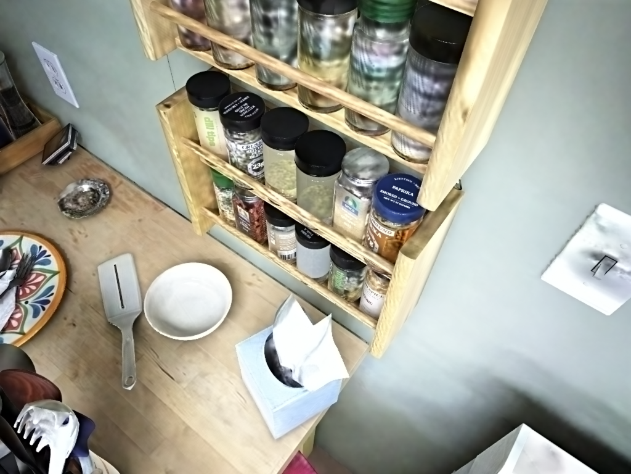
Need to know if the slotted spatula at pixel (128, 271) is further from the camera than the wooden spice shelf at pixel (192, 186). Write 1 for yes and 0 for no.
=> 1
I'm checking: point (410, 214) further than 0.84 metres from the camera? Write 1 for yes and 0 for no.
=> 0
In this picture, how far from the camera is point (114, 196) (metres)?
=> 0.978 metres
Which one is closer up, point (436, 28) or point (7, 36)?
=> point (436, 28)
Pick the nearer of the white bowl at pixel (178, 314) and point (456, 144).
=> point (456, 144)
